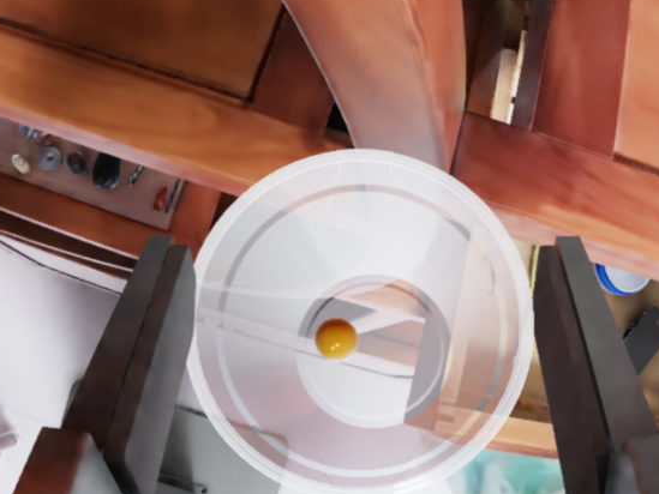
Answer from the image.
closer to viewer the clear plastic cup at <407, 395> vs the surface at <192, 229>: The clear plastic cup at <407, 395>
the surface at <91, 65> depth estimate: 26 centimetres
the surface at <287, 56>-the surface at <46, 206> closer to camera: The surface at <287, 56>
viewer distance to the surface at <425, 61>: 13 centimetres
